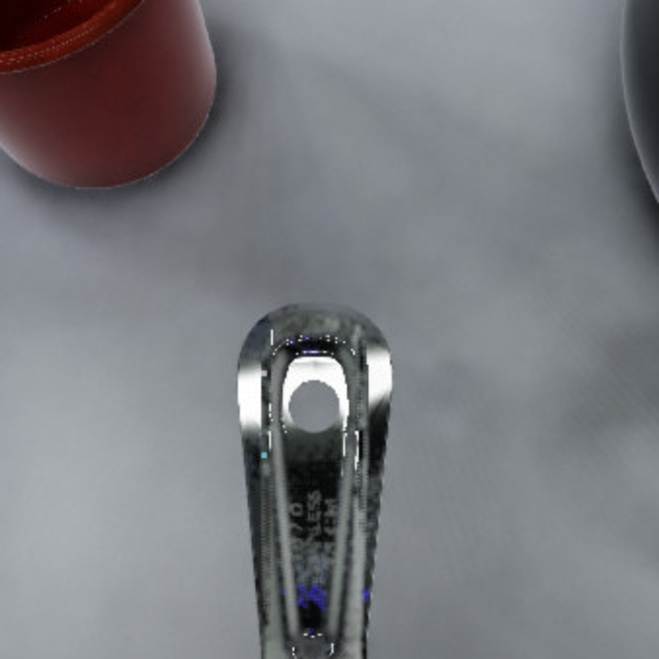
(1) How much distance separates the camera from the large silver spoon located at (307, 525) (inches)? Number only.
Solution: 5.2
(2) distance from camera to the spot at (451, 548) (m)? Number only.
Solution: 0.220
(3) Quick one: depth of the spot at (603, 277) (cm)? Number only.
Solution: 23.9
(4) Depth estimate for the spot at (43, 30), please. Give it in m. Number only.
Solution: 0.264
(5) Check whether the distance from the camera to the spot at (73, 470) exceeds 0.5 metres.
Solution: No.
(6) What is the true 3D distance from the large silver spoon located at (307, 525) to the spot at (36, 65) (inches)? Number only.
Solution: 4.8
